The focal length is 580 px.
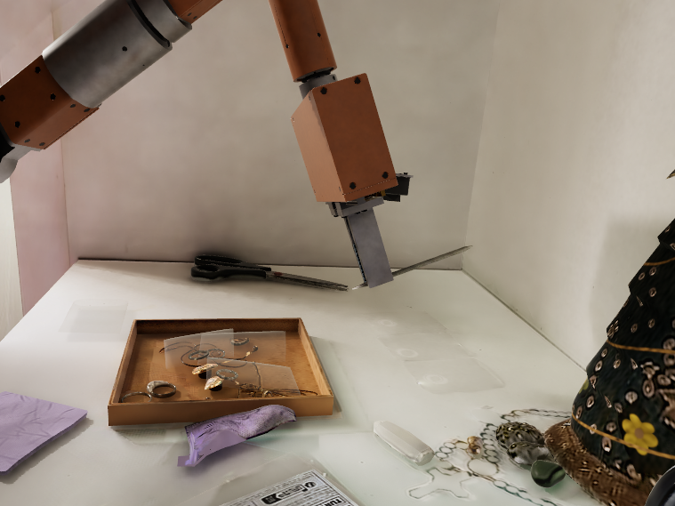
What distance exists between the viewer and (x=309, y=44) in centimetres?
49.0

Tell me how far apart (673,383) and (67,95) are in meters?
0.491

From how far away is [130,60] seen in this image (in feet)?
1.555

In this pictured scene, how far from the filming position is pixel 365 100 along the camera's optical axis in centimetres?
44.3

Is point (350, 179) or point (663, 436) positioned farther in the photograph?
point (350, 179)

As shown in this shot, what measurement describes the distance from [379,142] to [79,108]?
259mm

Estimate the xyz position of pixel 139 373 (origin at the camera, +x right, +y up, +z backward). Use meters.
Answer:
(-0.165, -0.101, -0.480)

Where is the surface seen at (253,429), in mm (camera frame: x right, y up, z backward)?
(-58, -122, -395)

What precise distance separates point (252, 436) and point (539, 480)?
0.191 m

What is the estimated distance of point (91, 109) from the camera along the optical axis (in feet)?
1.686

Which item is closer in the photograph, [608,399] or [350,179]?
[608,399]

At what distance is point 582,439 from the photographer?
406mm

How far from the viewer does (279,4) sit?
1.603 feet

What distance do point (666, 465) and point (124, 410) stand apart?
1.168 feet

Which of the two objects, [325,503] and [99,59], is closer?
[325,503]

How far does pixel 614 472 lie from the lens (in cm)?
37.3

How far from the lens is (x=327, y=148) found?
0.450 meters
